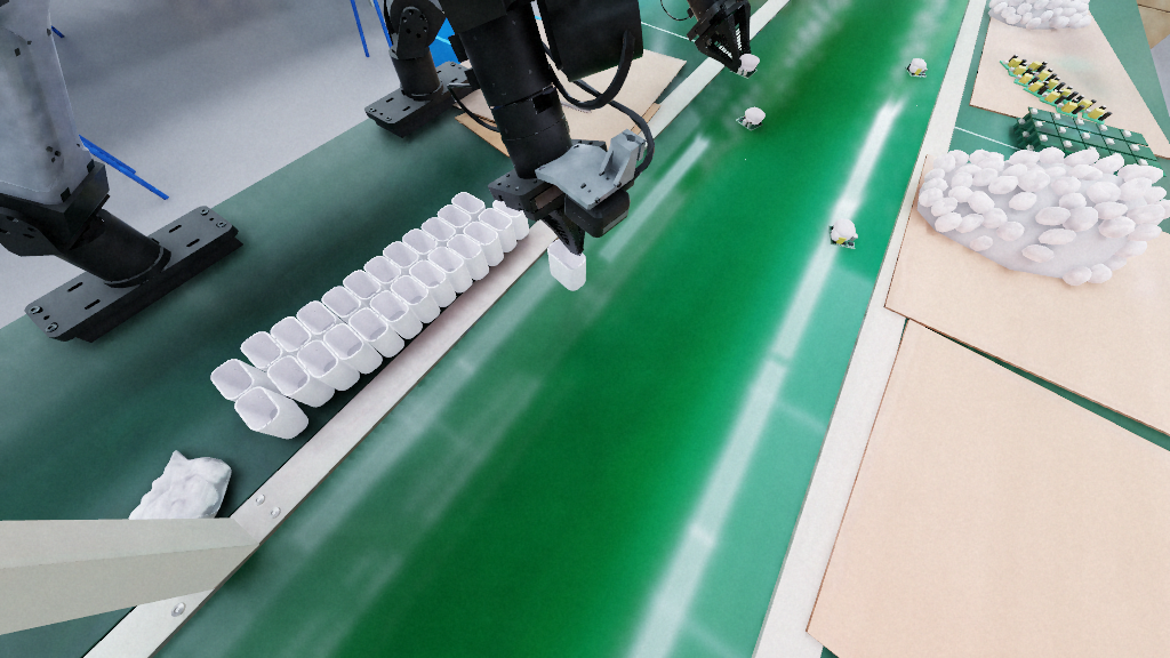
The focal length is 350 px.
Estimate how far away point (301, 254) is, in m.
0.462
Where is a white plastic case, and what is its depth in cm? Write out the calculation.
Pixel: (571, 270)
Opposite edges: (549, 245), (584, 281)
Apparent size = sqrt((584 - 549)**2 + (281 - 245)**2) = 50 px
Real size ~ 5.7 cm
Distance = focal length * real size / apparent size = 350 * 5.7 / 50 = 39.9 cm
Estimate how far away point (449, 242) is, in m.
0.429
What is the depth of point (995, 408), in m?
0.395
